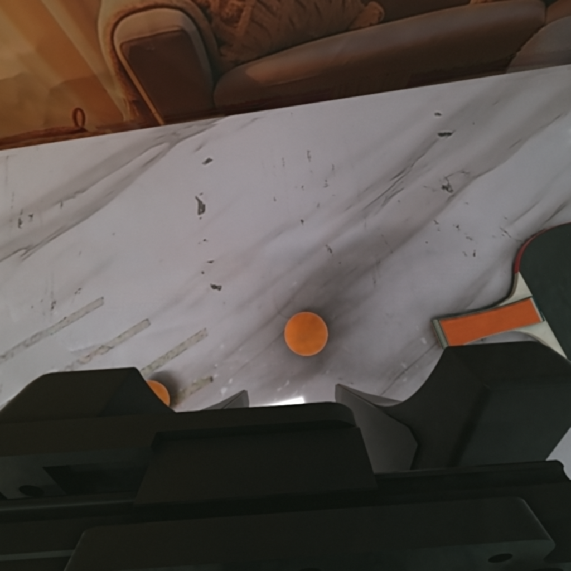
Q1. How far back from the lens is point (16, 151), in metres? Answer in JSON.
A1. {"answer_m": 0.311}

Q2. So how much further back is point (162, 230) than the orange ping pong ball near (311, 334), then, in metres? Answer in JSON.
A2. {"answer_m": 0.067}

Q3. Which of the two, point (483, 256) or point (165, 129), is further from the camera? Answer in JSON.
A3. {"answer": "point (165, 129)"}

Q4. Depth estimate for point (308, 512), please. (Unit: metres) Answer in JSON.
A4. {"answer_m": 0.028}

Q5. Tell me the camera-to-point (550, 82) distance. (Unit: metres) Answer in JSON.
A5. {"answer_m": 0.315}

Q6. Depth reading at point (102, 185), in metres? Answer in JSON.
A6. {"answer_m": 0.298}

